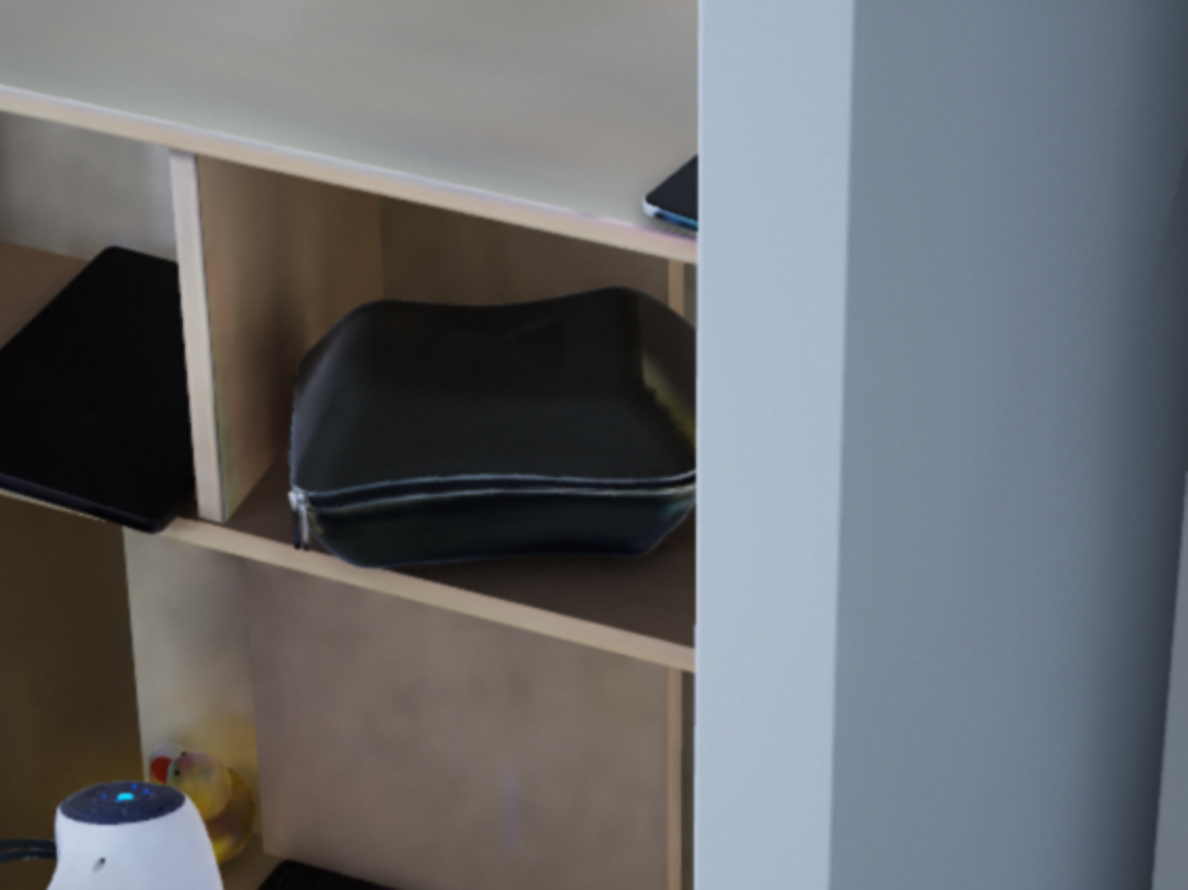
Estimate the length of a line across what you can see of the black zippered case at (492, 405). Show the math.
Actual span ≈ 14.5 cm
Endpoints: (488, 305), (499, 557)
Span in the image = √((499 - 488)² + (557 - 305)²) = 252 px
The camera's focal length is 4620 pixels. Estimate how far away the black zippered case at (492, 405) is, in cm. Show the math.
Depth = focal length × actual span / span in the image = 4620 × 14.5 / 252 = 265.8 cm
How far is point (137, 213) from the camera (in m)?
2.963
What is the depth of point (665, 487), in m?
2.586
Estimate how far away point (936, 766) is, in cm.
111.1
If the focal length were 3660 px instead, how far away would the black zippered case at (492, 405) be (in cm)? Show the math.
Depth = focal length × actual span / span in the image = 3660 × 14.5 / 252 = 210.6 cm
